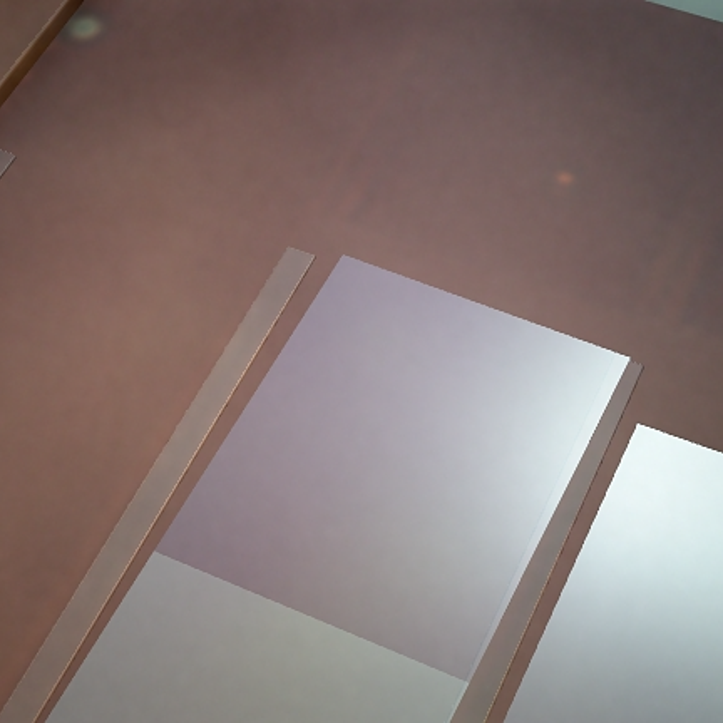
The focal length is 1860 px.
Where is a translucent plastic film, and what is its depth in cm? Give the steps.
Position in the image: (382, 476)
Endpoints: (212, 460), (491, 638)
Apparent size = √((491 - 212)² + (638 - 460)²) = 331 px
True size ≈ 4.0 cm
Distance = focal length × true size / apparent size = 1860 × 4.0 / 331 = 22.5 cm
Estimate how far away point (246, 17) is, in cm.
27.3
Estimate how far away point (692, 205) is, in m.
0.250
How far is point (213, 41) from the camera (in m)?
0.270
